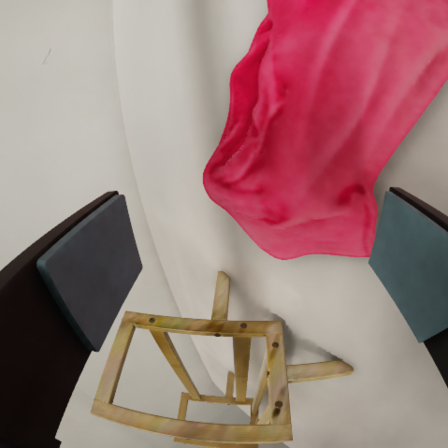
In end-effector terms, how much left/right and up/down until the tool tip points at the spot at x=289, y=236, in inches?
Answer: right 1.1; down 1.9
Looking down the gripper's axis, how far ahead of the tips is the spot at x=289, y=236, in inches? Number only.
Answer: 3.2
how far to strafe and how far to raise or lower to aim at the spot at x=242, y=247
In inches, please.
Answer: left 0.2; down 4.3
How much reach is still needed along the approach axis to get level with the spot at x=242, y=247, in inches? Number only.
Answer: 6.4
